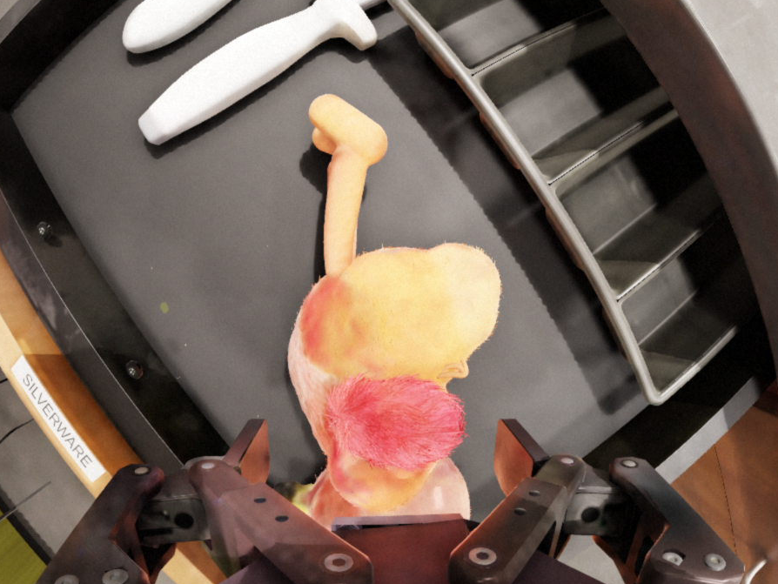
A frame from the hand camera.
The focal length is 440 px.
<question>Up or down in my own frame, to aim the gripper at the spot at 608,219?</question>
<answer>up</answer>
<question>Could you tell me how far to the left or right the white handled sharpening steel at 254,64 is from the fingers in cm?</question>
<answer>left by 6.1</answer>
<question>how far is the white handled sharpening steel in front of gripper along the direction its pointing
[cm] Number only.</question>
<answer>5.0</answer>
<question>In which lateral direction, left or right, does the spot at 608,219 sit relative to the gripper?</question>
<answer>right</answer>
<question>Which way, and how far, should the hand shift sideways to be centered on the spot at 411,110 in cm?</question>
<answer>right by 1.9</answer>
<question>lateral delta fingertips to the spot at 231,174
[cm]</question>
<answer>left by 7.7</answer>
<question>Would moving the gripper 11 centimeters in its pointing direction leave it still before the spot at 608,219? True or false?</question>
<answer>False</answer>
